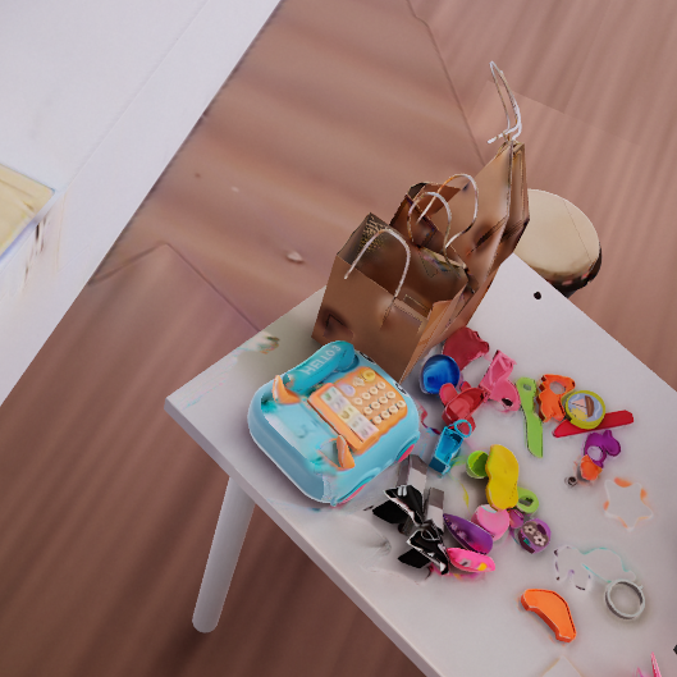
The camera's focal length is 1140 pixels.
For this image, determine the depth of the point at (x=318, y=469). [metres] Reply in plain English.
Roughly 1.13 m from the viewpoint.
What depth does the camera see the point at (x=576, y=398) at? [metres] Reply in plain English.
I'd estimate 1.33 m.
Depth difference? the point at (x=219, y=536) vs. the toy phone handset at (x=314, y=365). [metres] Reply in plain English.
Around 0.32 m, I think.
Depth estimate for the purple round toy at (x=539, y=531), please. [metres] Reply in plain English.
Its depth is about 1.21 m.
